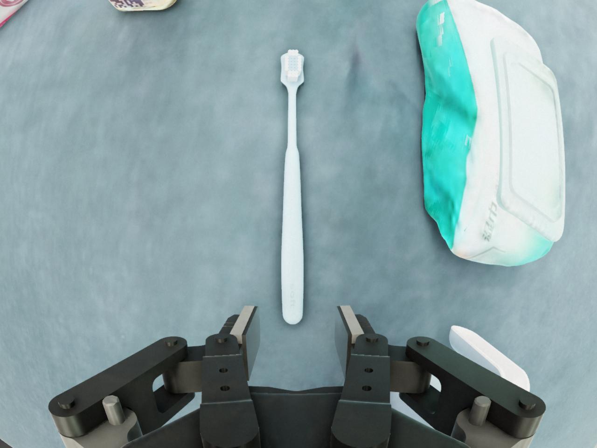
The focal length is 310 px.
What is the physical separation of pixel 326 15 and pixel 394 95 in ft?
0.26

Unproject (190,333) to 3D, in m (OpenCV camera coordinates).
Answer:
(-0.080, 0.081, 0.210)

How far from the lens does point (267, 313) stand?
0.21m

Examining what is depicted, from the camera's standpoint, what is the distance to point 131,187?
201 mm

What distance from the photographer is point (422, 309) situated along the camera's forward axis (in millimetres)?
211

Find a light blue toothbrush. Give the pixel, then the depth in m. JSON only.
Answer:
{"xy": [294, 240], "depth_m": 0.197}

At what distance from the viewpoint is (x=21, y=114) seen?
193mm

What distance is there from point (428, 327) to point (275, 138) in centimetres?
17.7

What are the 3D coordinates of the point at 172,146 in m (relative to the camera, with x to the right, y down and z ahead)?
(-0.088, -0.054, 0.199)

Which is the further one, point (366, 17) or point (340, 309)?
point (366, 17)

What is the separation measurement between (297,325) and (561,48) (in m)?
0.36

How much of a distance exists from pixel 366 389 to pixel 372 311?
0.14 meters

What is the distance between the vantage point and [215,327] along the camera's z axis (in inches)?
8.27

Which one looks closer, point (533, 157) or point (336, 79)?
point (533, 157)

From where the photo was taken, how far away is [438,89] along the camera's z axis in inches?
6.91

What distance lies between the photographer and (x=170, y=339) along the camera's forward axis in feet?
0.33

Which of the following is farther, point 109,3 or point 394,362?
point 109,3

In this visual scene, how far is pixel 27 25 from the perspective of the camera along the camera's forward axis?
0.603 feet
